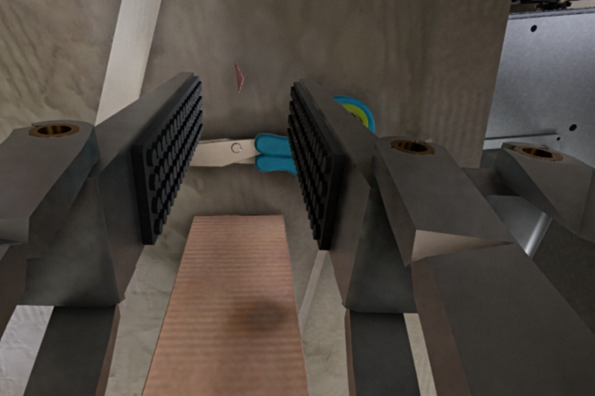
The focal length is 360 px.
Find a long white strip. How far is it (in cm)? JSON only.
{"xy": [144, 4], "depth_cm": 16.4}
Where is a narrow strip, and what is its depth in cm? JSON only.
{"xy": [308, 296], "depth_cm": 25.2}
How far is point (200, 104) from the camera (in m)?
0.122
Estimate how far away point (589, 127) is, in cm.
64.7
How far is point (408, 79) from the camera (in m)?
0.186
